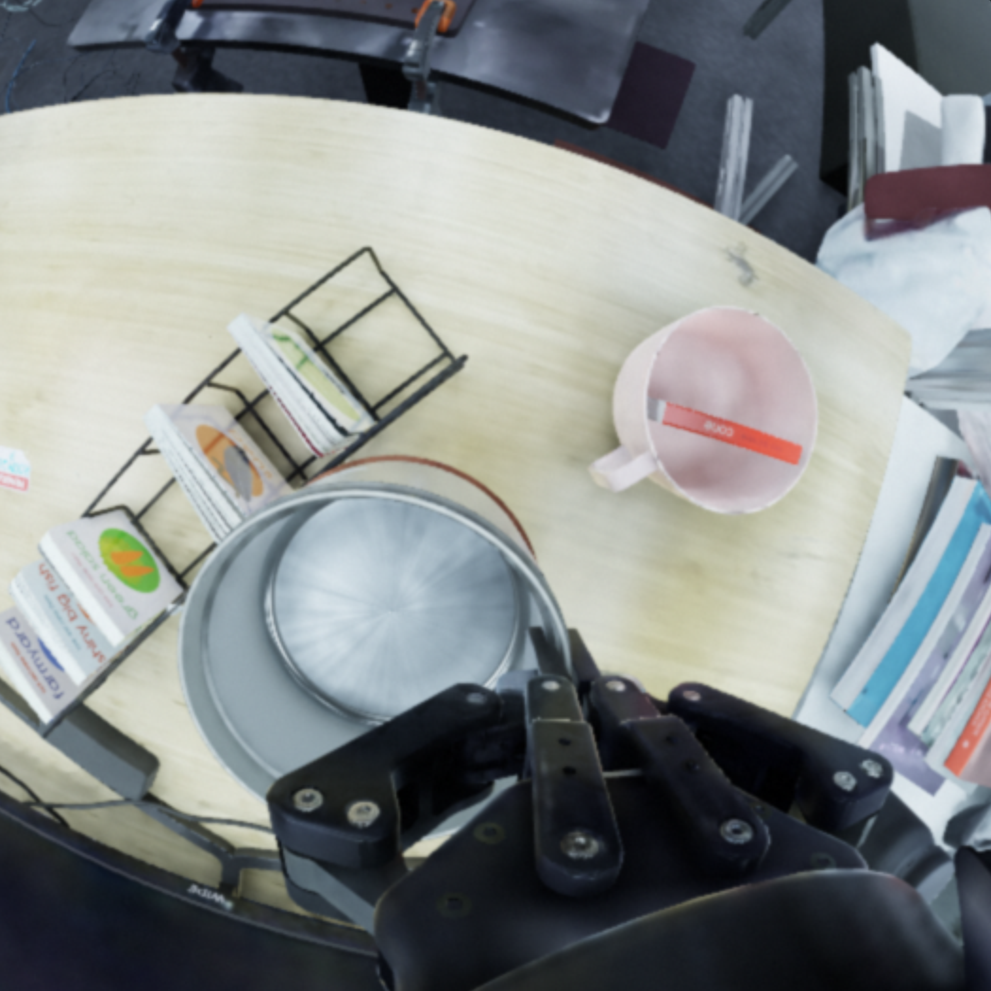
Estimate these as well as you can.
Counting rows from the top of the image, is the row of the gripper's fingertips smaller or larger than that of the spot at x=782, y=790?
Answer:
The row number is smaller for the gripper's fingertips.
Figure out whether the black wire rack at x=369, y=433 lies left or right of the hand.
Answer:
In this image, the black wire rack at x=369, y=433 sits on the gripper's left.
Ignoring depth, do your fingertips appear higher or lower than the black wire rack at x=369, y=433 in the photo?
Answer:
In the photo, the fingertips appear lower than the black wire rack at x=369, y=433.
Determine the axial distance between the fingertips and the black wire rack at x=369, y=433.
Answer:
The axial distance from the jaws to the black wire rack at x=369, y=433 is 113 mm.
